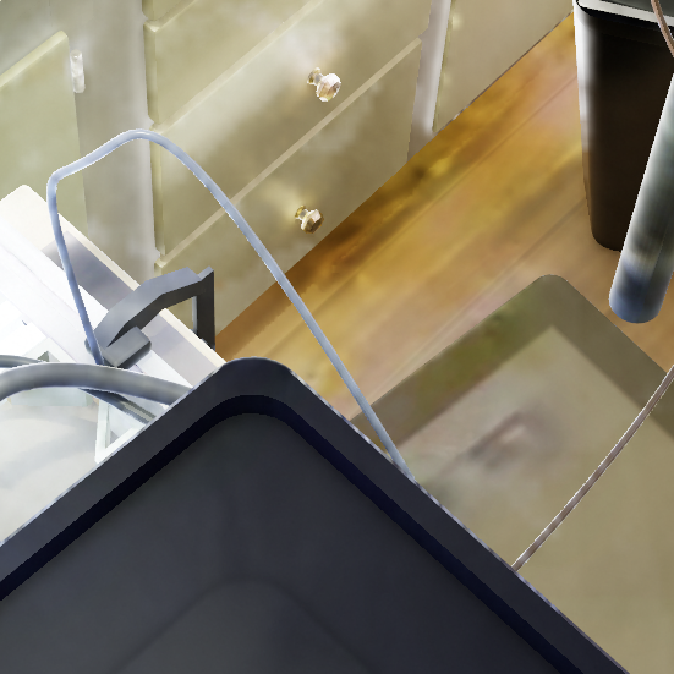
Estimate the camera's range to the cord located at (96, 354).

approximately 1.20m

Distance of pixel (598, 31) from the lens?

approximately 1.99m

how far the cord located at (96, 354) from pixel (598, 31)

approximately 0.94m

If you measured straight from pixel (613, 662) to pixel (566, 186) with a ruler, what would you get?

approximately 1.55m

Which is nearer in depth, pixel (580, 394) or pixel (129, 324)?

pixel (129, 324)

Not the pixel distance, the real one: how far is pixel (580, 394) from pixel (129, 324)?

approximately 1.19m

Distance of pixel (650, 577) from the lens?

approximately 2.24m

